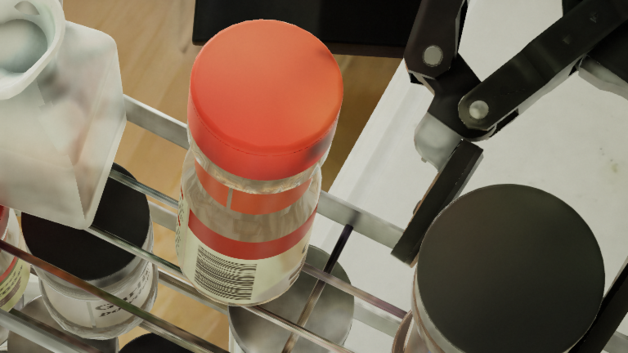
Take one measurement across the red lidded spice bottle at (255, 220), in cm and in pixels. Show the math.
Actual size ~ 4.3 cm
Opposite edges: (178, 207), (312, 230)
Apparent size = sqrt((312 - 178)**2 + (230 - 207)**2) = 136 px
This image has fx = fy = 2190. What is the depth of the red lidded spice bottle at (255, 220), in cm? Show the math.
Distance = focal length * actual size / apparent size = 2190 * 4.3 / 136 = 69.2 cm
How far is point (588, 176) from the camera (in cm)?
146.5
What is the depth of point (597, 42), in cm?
58.3
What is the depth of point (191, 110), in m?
0.632
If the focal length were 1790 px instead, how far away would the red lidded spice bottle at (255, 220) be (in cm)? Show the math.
Distance = focal length * actual size / apparent size = 1790 * 4.3 / 136 = 56.6 cm
